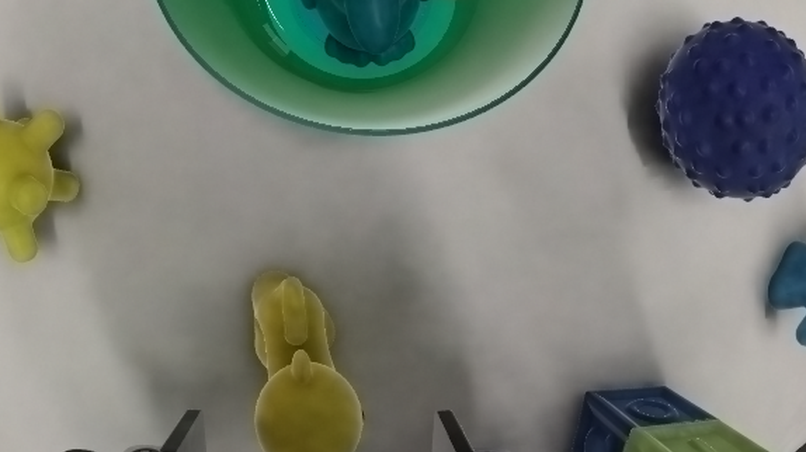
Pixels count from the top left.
- lateral correction for the light blue toy @ (802, 281): Right: 26.9 cm
- gap fingertips the spot at pixel (379, 163): 11.5 cm
- the spot at pixel (96, 6) relative to gripper: Left: 11.3 cm, then up: 18.0 cm, then forward: 4.7 cm
- the light blue toy @ (802, 281) forward distance from tips along the gripper's pointing direction: 2.2 cm
- Camera frame vertical offset sign from the gripper's centerline for the light blue toy @ (802, 281): Up
